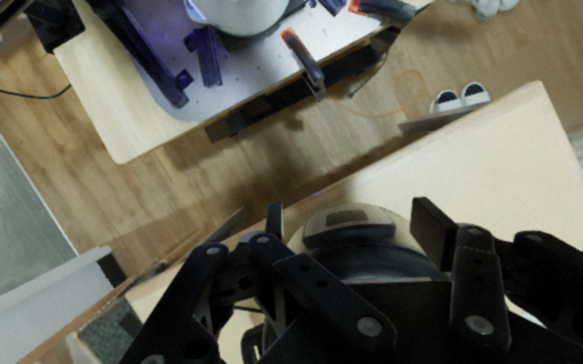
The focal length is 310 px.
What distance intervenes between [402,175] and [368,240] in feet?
0.804

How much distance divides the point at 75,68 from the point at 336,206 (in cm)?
51.5

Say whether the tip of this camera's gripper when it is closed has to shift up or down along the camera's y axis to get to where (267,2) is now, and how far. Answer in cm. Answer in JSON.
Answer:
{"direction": "up", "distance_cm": 26.0}

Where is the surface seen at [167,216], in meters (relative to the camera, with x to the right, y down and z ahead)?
(-0.588, 0.165, 1.456)

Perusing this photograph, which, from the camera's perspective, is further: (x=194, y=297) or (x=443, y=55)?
(x=443, y=55)

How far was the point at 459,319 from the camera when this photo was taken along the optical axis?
2.84 inches

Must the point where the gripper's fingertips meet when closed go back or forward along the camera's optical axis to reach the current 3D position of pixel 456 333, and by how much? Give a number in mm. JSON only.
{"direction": "back", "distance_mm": 102}

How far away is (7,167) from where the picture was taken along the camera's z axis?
149.9 cm

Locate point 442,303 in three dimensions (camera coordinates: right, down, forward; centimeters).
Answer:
(4.3, 3.4, 8.7)

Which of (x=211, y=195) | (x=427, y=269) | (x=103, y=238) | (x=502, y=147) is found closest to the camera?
(x=427, y=269)

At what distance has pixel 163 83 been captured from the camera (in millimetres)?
498

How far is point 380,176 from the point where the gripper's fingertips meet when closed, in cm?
41.8

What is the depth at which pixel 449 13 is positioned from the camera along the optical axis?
119.7 cm

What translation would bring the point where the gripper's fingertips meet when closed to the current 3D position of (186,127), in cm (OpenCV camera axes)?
(-21.6, -11.2, 36.6)

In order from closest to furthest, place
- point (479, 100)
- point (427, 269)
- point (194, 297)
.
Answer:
point (194, 297) < point (427, 269) < point (479, 100)

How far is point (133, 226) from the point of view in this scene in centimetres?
148.3

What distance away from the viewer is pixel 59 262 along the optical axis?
1.556m

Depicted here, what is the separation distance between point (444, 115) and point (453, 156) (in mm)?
353

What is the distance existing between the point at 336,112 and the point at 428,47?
1.440 feet

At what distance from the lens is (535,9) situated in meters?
1.166

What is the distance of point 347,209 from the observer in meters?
0.458

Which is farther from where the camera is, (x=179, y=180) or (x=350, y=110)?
(x=179, y=180)

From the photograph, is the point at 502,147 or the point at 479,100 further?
the point at 479,100

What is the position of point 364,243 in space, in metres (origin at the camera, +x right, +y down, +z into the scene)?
(0.085, 0.072, 0.352)

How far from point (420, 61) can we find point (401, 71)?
0.267 ft

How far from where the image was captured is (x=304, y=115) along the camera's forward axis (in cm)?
131.6

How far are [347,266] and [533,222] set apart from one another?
433mm
